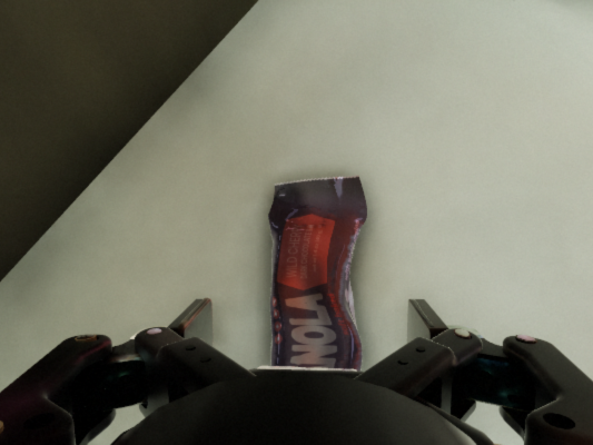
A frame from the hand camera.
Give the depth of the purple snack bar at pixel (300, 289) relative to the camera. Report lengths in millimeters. 199 millimeters.
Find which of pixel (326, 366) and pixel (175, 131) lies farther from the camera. Pixel (175, 131).
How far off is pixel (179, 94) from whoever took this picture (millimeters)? 277 millimeters.
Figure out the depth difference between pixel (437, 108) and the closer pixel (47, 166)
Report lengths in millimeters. 44 millimeters.
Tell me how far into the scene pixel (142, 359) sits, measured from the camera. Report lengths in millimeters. 128 millimeters.
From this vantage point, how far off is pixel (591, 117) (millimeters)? 254 millimeters.
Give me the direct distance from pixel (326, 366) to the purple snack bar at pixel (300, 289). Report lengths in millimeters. 38 millimeters.
